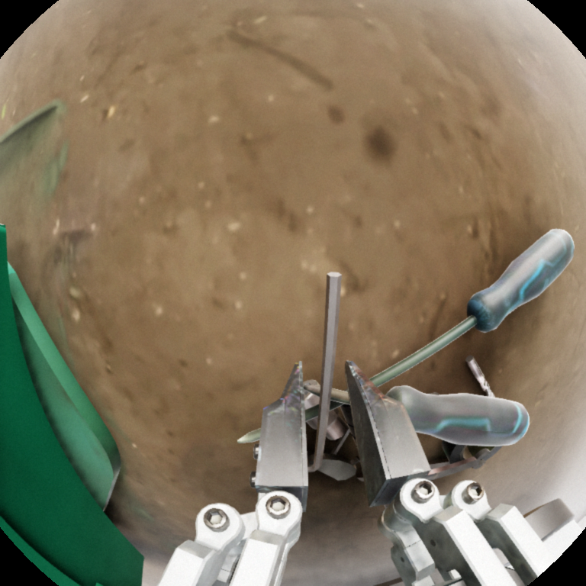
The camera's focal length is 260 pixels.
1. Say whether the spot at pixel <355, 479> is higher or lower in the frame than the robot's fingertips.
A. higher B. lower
B.
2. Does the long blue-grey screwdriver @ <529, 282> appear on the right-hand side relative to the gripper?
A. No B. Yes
B.
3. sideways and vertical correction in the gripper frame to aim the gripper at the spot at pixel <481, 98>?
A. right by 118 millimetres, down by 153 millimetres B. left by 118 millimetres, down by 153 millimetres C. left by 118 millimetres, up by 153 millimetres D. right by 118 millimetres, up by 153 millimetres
D.
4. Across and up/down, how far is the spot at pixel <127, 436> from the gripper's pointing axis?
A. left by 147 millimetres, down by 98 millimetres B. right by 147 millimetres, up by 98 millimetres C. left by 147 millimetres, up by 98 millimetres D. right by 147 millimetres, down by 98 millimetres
A.
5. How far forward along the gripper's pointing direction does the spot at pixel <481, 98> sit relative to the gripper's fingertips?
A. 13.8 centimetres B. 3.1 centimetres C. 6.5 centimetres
C.
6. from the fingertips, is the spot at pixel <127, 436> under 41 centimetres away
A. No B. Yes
B.
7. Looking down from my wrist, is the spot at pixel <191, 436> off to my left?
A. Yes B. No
A.
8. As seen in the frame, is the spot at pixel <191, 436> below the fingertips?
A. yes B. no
A.
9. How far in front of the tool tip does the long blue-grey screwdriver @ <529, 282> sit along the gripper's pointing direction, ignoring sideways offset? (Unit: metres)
0.012 metres.
